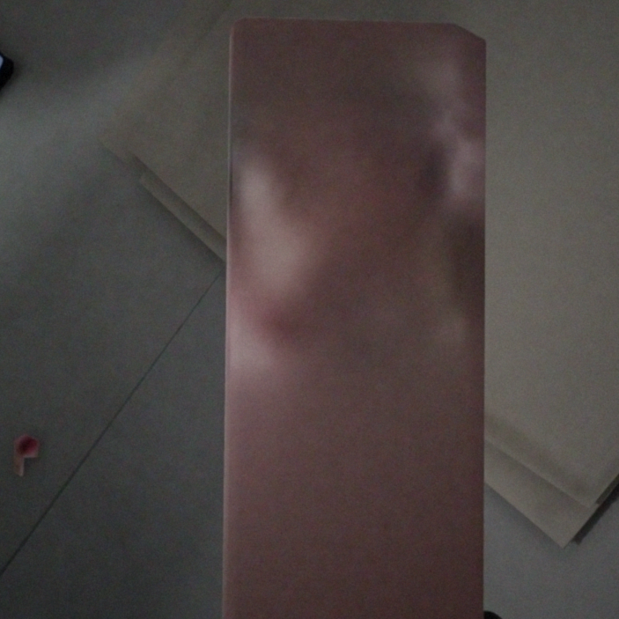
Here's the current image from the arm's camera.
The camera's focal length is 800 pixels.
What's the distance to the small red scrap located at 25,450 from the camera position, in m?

about 0.350 m

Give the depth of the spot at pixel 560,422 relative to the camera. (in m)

about 0.217 m

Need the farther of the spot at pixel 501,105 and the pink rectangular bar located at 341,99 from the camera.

the spot at pixel 501,105

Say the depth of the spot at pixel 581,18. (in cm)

about 26.7 cm

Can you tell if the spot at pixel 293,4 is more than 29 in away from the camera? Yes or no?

no

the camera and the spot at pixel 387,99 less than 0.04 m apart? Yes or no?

no

